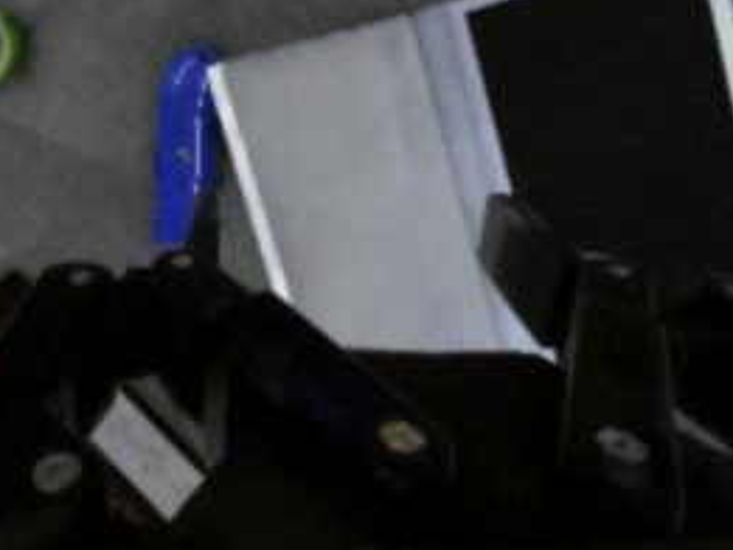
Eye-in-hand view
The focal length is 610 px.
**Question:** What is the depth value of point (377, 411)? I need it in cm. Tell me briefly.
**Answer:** Point (377, 411) is at a depth of 8.1 centimeters.

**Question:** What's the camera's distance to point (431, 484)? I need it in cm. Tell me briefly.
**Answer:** In this image, the depth of point (431, 484) is roughly 7.5 centimeters.

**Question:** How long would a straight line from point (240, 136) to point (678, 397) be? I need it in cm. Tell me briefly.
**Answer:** The segment joining point (240, 136) and point (678, 397) has a length of 12.7 centimeters.

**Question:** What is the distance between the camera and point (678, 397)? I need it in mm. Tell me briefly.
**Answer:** The depth of point (678, 397) is 143 millimeters.

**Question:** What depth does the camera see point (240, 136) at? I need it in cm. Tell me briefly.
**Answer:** The distance between the lens and point (240, 136) is 18.6 centimeters.

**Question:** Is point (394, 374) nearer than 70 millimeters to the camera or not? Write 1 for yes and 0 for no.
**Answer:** 0

